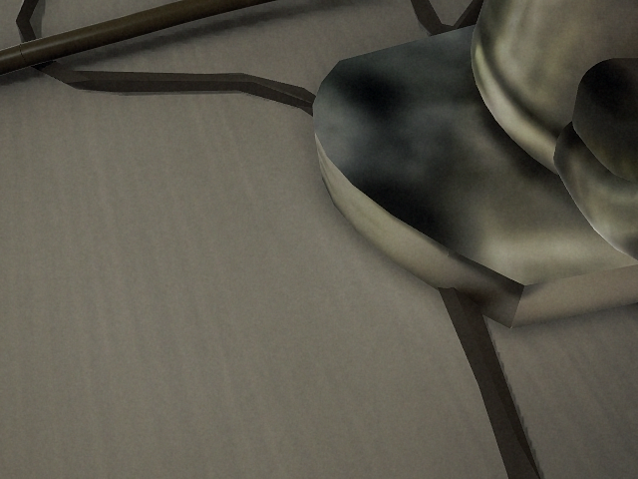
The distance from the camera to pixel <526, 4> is 15 centimetres.
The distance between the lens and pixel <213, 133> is 21 centimetres.
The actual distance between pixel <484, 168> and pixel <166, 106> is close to 12 centimetres.
